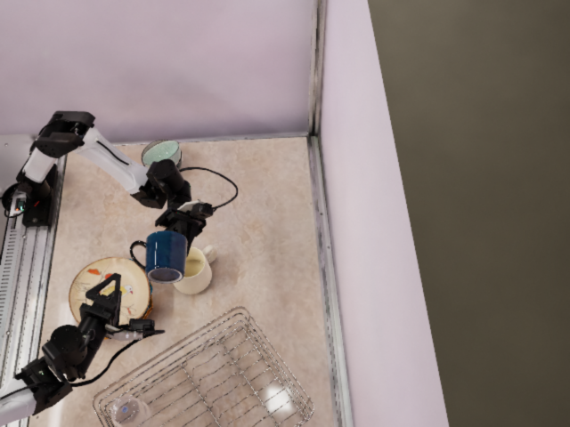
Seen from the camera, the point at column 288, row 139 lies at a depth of 1.93 m.
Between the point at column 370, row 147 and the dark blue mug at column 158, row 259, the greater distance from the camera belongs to the dark blue mug at column 158, row 259.
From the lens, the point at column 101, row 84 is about 1.78 m away.
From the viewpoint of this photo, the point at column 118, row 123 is 1.92 m away.
